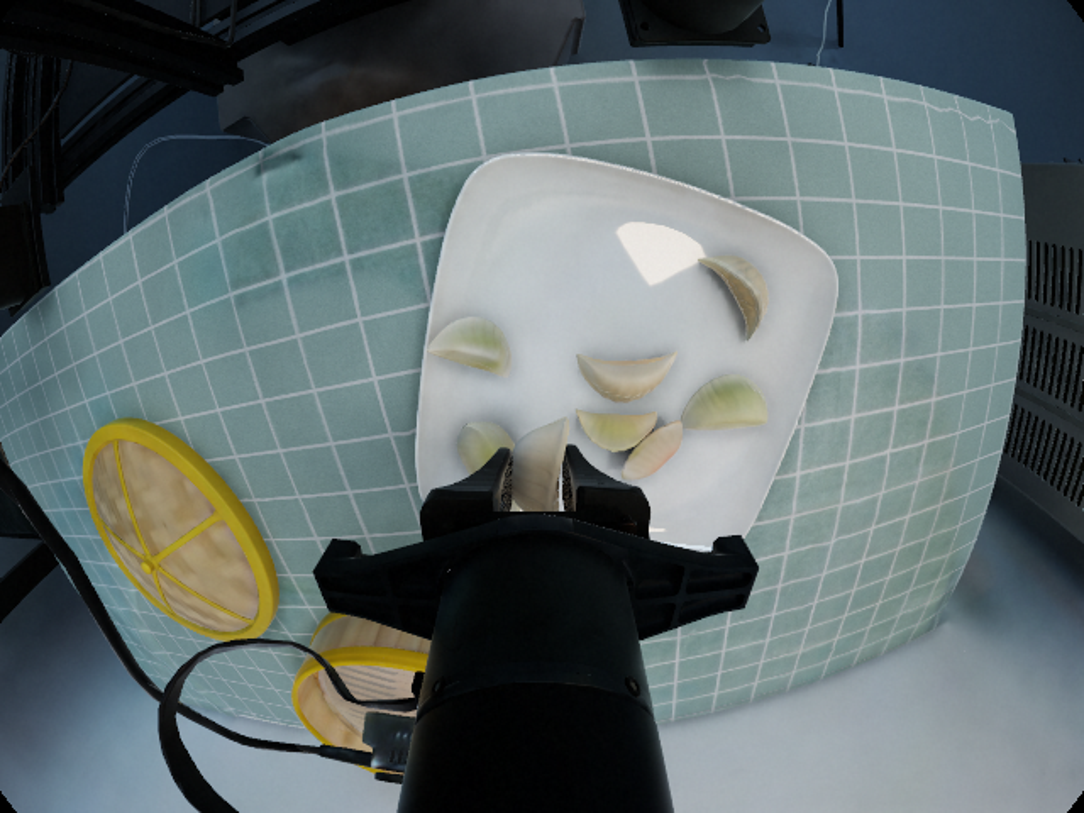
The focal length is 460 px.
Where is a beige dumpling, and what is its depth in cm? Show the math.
Location: (646, 371)
Endpoints: (584, 379), (665, 376)
Size in the image = sqrt((665 - 584)^2 + (379 - 376)^2) = 81 px
Real size ≈ 4.7 cm
Distance = focal length * real size / size in the image = 460 * 4.7 / 81 = 26.7 cm
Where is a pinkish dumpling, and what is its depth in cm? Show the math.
Location: (664, 439)
Endpoints: (626, 479), (682, 423)
Size in the image = sqrt((682 - 626)^2 + (479 - 423)^2) = 79 px
Real size ≈ 4.7 cm
Distance = focal length * real size / size in the image = 460 * 4.7 / 79 = 27.4 cm
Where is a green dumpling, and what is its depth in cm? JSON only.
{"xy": [718, 398], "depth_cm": 25.5}
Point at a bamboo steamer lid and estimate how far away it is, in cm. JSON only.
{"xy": [170, 539], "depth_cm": 29.7}
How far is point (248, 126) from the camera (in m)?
0.655
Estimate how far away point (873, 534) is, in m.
0.329
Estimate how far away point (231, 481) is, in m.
0.309
